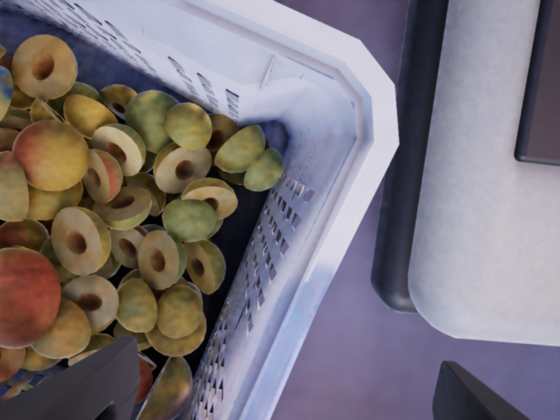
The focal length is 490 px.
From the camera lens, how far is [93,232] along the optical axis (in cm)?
37.4

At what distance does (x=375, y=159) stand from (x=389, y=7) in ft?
1.079

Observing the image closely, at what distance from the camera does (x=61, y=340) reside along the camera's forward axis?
380 mm

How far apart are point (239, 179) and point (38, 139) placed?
17.1 centimetres

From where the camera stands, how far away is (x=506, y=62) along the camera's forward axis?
0.321 meters

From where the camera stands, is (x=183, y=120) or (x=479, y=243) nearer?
(x=479, y=243)

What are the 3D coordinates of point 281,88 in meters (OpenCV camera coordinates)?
(0.001, -0.066, 0.265)

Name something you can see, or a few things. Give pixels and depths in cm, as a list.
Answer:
- pitted peach (85,255): 38.2 cm

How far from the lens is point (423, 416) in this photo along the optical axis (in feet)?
1.817

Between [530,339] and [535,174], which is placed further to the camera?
[530,339]

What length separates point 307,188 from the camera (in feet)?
0.986

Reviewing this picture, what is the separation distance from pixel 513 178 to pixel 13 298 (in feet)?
1.175

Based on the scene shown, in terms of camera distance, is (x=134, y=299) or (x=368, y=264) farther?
(x=368, y=264)

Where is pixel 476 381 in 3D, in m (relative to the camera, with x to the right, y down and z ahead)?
(0.039, 0.034, 0.097)

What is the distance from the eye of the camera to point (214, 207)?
16.77 inches

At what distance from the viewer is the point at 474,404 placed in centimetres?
9.0

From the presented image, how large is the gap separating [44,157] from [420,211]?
0.942 feet

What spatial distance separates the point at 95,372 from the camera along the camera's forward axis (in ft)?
0.297
